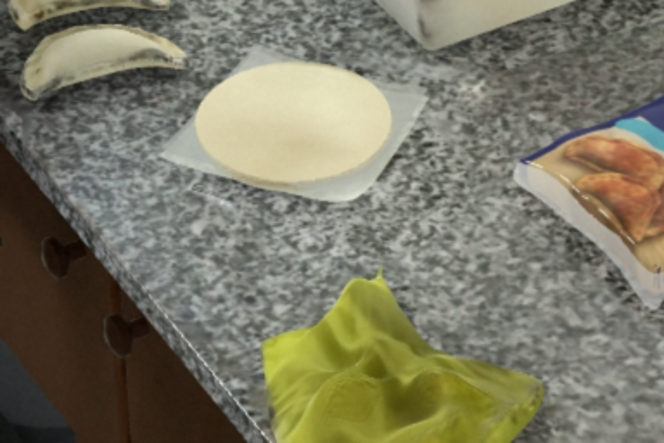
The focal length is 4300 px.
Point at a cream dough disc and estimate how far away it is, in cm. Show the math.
Location: (308, 115)
Edge pixels: (195, 122), (392, 122)
Size in the image = 392 − 195 = 197 px
Actual size ≈ 11.9 cm
Distance = focal length × actual size ÷ size in the image = 4300 × 11.9 ÷ 197 = 259.7 cm
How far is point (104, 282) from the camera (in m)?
2.742
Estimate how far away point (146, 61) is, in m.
2.651
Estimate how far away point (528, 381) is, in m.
2.408
